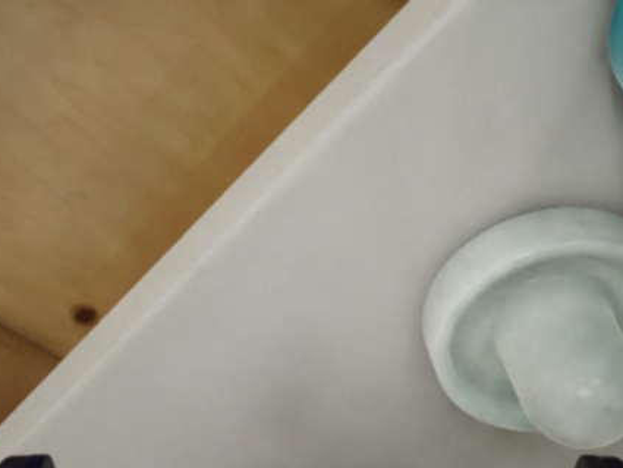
Prompt: Which is nearer to the camera, would you say: the spot at pixel (x=98, y=210) or the round white kitchenware at (x=612, y=310)?
Response: Should be the round white kitchenware at (x=612, y=310).

Prompt: Range to the spot at pixel (x=377, y=418)? In m, please.
Response: Depth: 0.337m.

Prompt: Estimate the camera's range to the spot at pixel (x=50, y=165). In m, please.
Response: Maybe 0.443m.

Prompt: Say the depth of the spot at pixel (x=568, y=407). In m, please.
Response: Maybe 0.248m.

Prompt: How far back from the lens is the spot at pixel (x=400, y=257)? In m, please.
Response: The spot at pixel (x=400, y=257) sits about 0.287m away.

